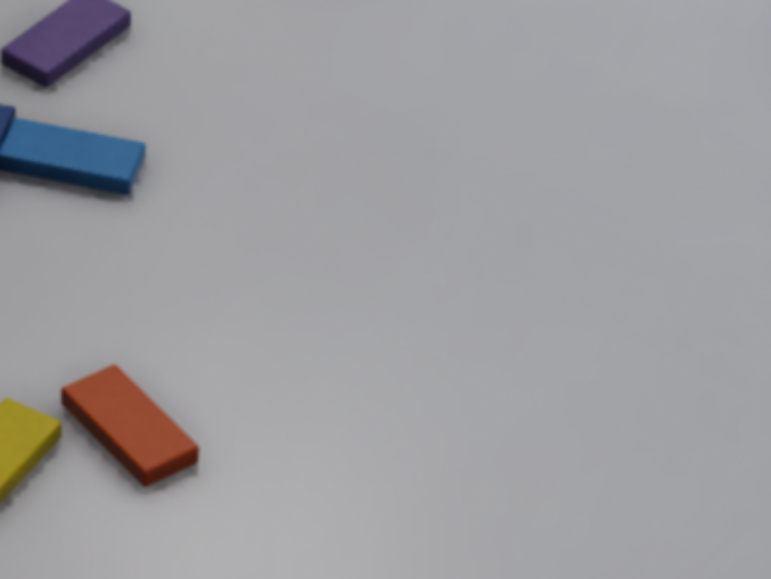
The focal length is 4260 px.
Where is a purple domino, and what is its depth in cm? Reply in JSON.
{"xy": [81, 14], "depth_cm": 137.4}
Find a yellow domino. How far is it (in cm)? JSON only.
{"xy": [14, 437], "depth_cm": 122.6}
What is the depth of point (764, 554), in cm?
120.3
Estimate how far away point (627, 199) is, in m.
1.32
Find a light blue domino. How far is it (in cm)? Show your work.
Pixel: (74, 149)
Edges: (2, 143), (140, 170)
Apparent span = sqrt((140 - 2)^2 + (170 - 143)^2) = 141 px
Real span ≈ 4.4 cm
Distance = focal length * real span / apparent span = 4260 * 4.4 / 141 = 132.9 cm
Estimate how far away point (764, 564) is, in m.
1.20
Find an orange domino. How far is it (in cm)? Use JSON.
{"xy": [93, 402], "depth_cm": 123.7}
